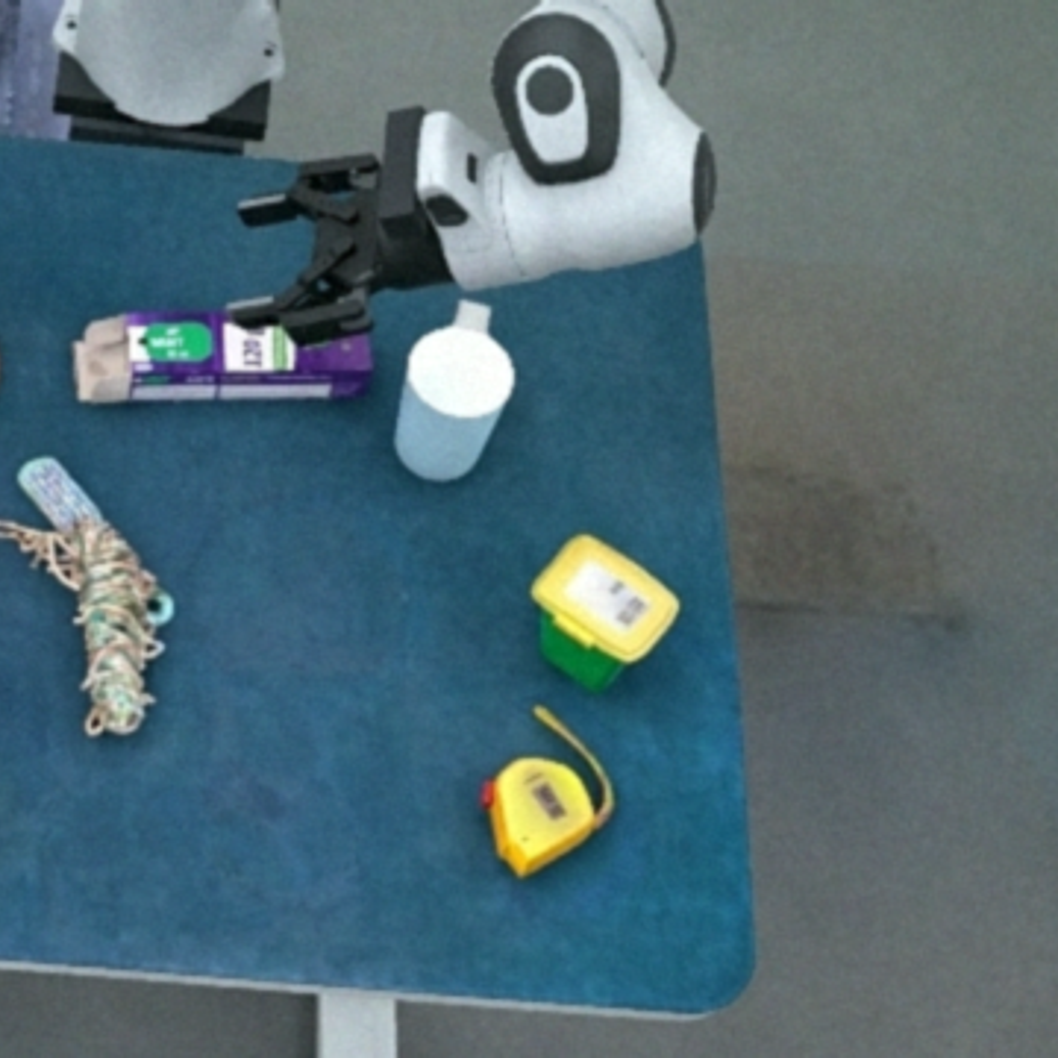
A gripper closing on the green container needs an opening of about 0.09 m.
The distance between the lens and the green container is 2.29 m.
